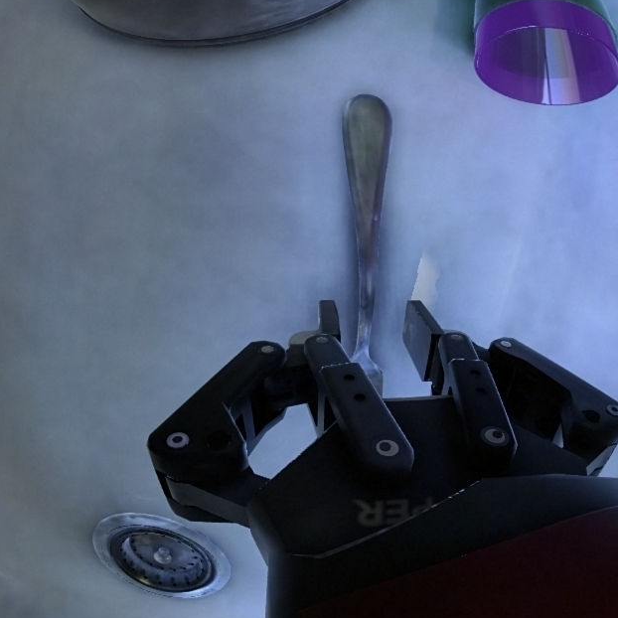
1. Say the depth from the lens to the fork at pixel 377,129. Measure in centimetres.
16.2
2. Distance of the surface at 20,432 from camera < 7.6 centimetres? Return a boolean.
false
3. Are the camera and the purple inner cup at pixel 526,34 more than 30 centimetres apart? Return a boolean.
false
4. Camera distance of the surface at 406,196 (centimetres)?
17.6
